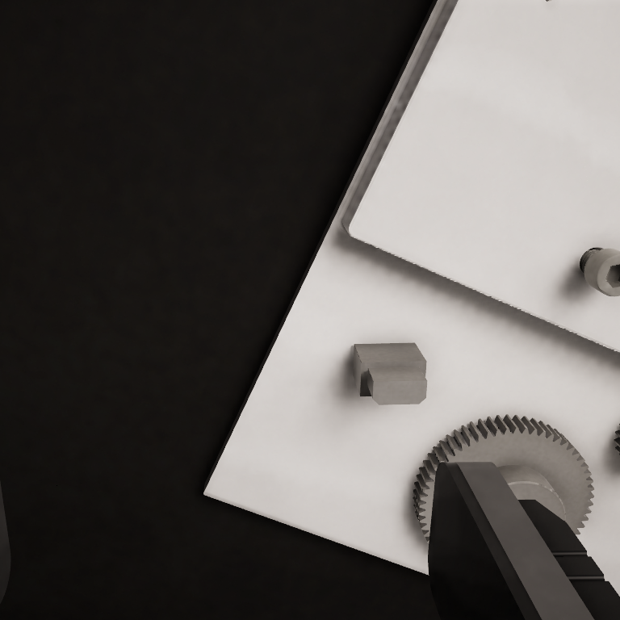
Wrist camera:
the socket head screw seen at (611, 267) L-R distance from jaws	11 cm right.
required lateral move for the spot at pixel (571, 456)	Right.
the spot at pixel (167, 302) offset from gripper (L/R)	3 cm left.
axial distance tip to the socket head screw seen at (611, 267)	11 cm.
